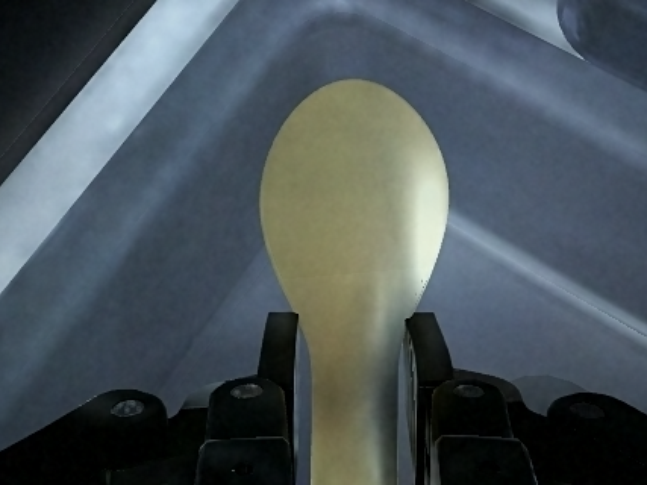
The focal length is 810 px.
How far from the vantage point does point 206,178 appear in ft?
0.601

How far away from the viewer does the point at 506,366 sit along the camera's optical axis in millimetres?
228

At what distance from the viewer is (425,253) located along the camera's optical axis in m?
0.172

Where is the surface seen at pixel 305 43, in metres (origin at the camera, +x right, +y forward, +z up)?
(-0.004, 0.188, 0.046)

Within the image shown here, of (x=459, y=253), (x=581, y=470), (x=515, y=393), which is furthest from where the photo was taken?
(x=459, y=253)

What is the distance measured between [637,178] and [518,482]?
95mm

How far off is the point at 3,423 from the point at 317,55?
10.6cm

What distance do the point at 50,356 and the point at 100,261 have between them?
21mm

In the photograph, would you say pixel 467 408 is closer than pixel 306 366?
Yes

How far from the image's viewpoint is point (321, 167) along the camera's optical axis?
181 mm

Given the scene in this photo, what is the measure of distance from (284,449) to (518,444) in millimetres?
31

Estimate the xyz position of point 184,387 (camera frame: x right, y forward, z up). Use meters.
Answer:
(-0.039, 0.231, -0.041)

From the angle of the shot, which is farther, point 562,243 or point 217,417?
point 562,243

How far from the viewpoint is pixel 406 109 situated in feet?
0.600

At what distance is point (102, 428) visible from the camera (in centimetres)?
12.0

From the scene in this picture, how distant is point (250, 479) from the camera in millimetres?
99

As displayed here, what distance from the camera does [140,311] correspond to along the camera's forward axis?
188 mm
